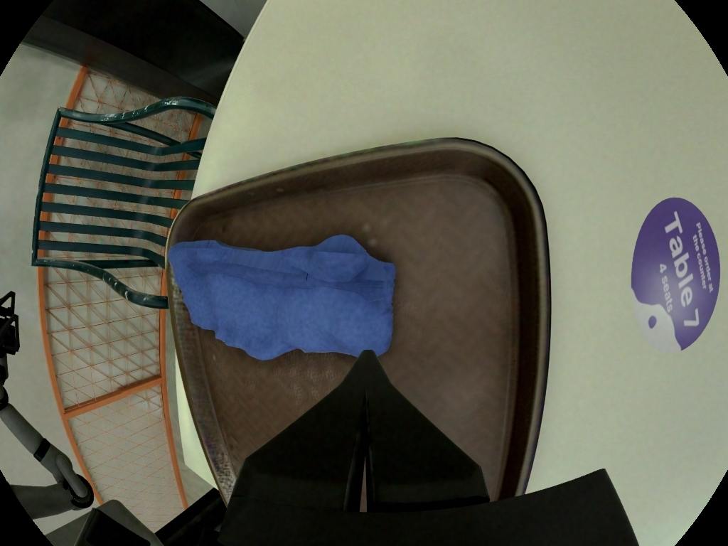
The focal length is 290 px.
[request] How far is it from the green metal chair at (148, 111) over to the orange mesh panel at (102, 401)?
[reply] Roughly 1.410 meters
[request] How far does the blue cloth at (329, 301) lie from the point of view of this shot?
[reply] Roughly 0.173 meters
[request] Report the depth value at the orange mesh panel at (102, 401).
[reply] Roughly 0.926 meters
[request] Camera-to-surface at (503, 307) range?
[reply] Roughly 0.167 meters
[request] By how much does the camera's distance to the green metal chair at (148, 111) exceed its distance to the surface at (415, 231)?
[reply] Roughly 0.326 meters
